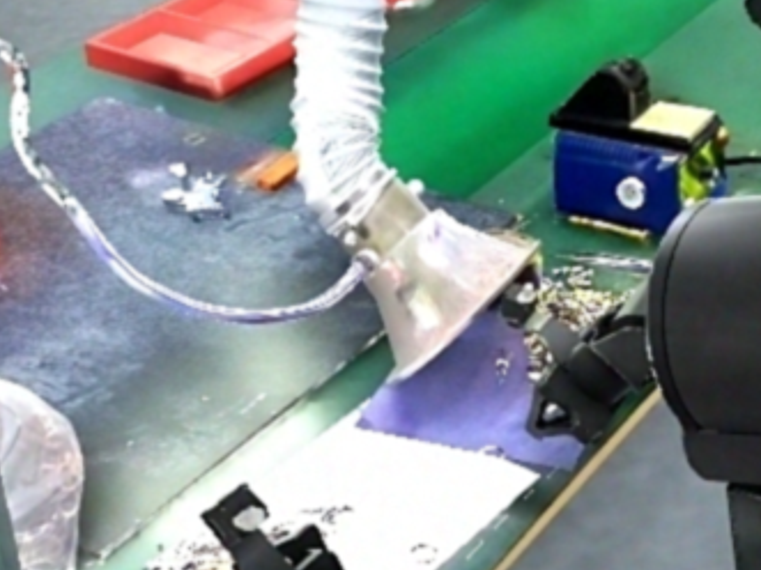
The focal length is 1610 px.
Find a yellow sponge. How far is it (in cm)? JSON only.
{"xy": [667, 125], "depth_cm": 177.3}
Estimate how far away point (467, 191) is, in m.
1.922
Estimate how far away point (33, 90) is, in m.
2.232
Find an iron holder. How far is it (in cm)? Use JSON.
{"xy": [608, 99], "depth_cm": 178.3}
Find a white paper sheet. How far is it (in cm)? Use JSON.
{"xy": [431, 506], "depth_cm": 143.8}
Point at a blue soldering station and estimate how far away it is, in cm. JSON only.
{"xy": [637, 196], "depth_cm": 177.2}
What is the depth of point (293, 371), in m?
1.616
